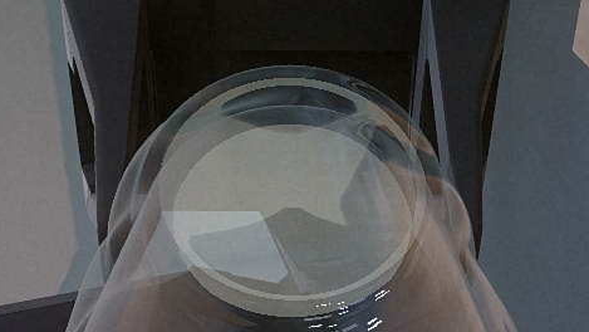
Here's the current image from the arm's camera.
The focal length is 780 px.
The point at (x=415, y=82) vs the point at (x=437, y=27): is the first one nearer the camera? Return a boolean.
false
For this image, determine the depth of the point at (x=354, y=54).
Estimated at 22.4cm.
Based on this photo, what's the distance between the point at (x=437, y=27) and the point at (x=476, y=116)?
Roughly 2.8cm.
Which sits in front relative to the camera, the point at (x=450, y=175) or the point at (x=276, y=16)?
It's the point at (x=450, y=175).
